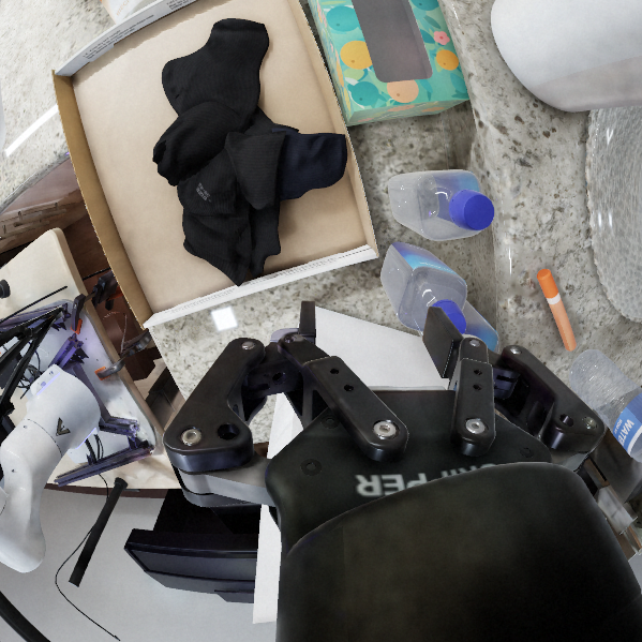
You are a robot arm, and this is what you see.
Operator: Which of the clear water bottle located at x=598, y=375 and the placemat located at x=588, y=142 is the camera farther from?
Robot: The clear water bottle.
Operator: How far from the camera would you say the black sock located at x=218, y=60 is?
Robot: 272 millimetres.
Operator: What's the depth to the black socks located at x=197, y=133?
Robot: 282 millimetres.
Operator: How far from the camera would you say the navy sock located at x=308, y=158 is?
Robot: 299 millimetres.
